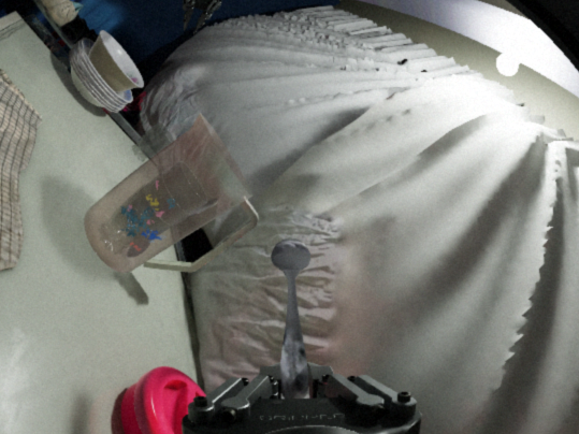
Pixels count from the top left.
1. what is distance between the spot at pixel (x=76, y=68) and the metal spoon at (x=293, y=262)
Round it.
25 inches
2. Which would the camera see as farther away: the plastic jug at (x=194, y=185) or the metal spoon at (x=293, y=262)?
the plastic jug
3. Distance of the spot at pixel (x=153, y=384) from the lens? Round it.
11 inches
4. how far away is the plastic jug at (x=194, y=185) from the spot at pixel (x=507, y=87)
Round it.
40 inches
